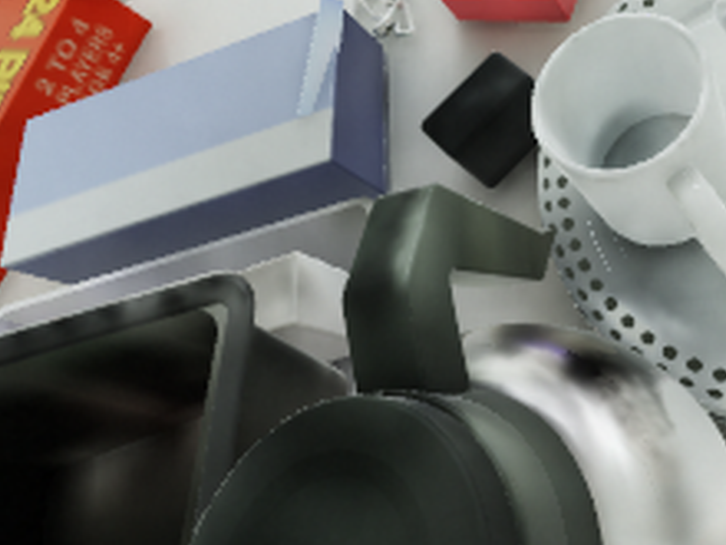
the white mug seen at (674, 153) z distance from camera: 22.0 cm
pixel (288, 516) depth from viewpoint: 19.0 cm
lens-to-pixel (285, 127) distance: 42.7 cm
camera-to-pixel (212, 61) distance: 49.3 cm
